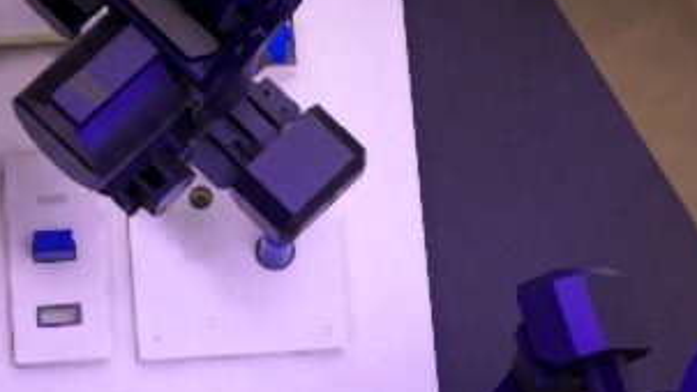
In this image, is the point at [165, 86] over 1 metre away from the camera? (yes/no) Answer: yes
How far does the camera sit from the point at [628, 388]? Report lengths in meters. Tell me briefly. Answer: Depth: 1.31 metres.
The point at [501, 164]: less than 2 metres from camera? (yes/no) Answer: yes
